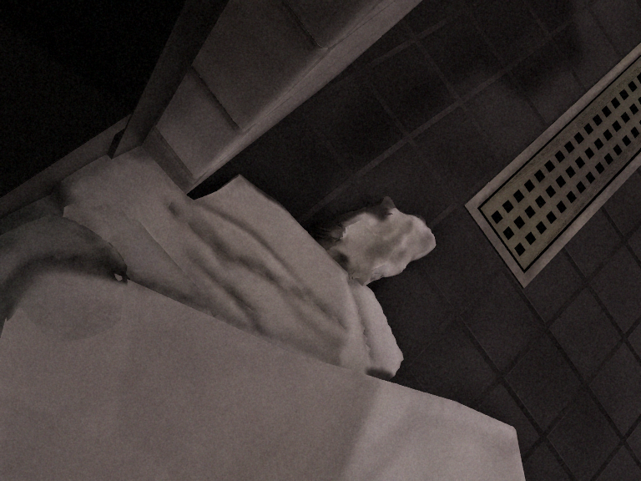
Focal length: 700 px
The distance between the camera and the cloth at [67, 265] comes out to thirty-three centimetres.
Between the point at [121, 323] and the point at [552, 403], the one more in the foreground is the point at [121, 323].
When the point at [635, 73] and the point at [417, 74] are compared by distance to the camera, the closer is the point at [417, 74].
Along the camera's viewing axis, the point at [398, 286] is forty-four centimetres out.
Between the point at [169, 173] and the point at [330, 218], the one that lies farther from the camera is the point at [330, 218].
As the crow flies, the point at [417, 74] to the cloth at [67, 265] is twenty-six centimetres.
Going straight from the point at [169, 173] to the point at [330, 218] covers twelve centimetres.
